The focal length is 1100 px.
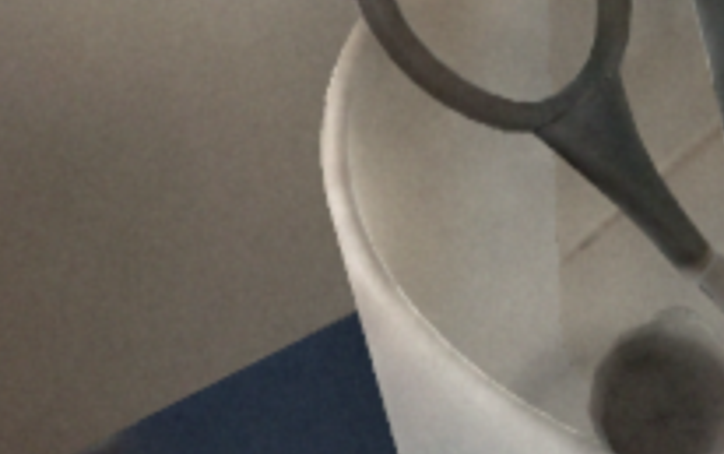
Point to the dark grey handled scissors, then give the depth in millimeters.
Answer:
(588, 131), 105 millimeters

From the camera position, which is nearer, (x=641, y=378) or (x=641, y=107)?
(x=641, y=378)

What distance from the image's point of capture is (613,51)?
0.106m

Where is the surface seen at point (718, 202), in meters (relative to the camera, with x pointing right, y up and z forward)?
(0.051, 0.003, 0.155)

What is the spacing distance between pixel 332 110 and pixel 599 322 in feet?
0.308

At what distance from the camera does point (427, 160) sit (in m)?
0.124

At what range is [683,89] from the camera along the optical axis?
0.459 feet

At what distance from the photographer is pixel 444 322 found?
0.471ft

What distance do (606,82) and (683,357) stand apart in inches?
2.02

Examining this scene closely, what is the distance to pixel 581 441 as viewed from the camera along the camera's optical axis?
0.072 m

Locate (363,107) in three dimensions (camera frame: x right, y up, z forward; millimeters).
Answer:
(0, 11, 103)

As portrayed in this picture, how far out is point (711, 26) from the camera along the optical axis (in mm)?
109

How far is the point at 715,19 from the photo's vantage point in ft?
0.357

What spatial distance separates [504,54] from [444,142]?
0.49 inches

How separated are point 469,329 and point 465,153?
3.2cm

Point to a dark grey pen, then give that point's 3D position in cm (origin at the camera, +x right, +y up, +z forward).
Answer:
(634, 399), at (1.4, -0.9, 5.8)

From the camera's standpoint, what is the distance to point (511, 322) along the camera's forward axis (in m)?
0.163
